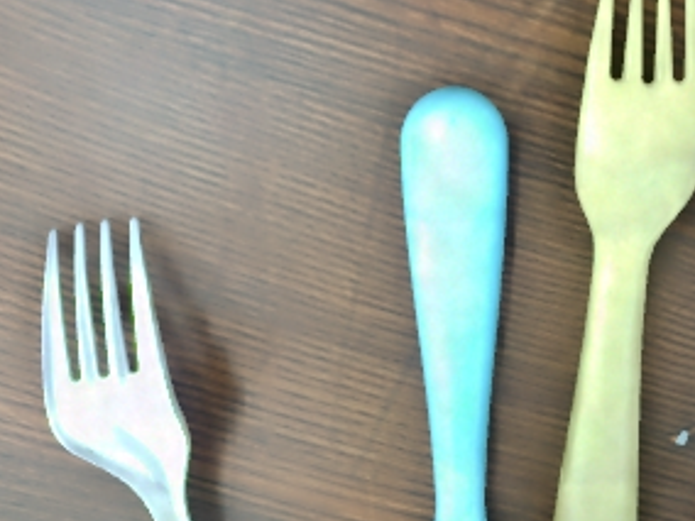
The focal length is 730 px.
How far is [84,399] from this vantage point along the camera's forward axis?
16.2 cm

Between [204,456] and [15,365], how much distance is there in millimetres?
47

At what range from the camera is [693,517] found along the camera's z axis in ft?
0.561

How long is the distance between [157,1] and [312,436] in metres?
0.099

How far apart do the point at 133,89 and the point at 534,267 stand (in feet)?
0.300

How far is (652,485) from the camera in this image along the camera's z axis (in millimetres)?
170

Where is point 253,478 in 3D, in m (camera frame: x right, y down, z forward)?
(-0.022, 0.054, 0.183)

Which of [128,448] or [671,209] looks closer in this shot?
[671,209]

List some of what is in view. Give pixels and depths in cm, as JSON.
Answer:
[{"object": "light blue fork", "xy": [453, 302], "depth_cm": 15.7}, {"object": "yellow fork", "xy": [659, 133], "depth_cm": 13.8}]

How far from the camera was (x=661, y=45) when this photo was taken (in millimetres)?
138

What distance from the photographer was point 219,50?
0.159 meters

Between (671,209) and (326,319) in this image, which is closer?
(671,209)

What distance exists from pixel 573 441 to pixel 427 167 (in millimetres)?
73

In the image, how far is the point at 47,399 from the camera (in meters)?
0.163

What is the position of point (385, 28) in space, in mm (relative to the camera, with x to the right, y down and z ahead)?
(9, -46, 153)

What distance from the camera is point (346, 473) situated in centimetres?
18.0

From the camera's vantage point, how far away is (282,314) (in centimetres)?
17.1

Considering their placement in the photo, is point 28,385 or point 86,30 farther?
point 28,385
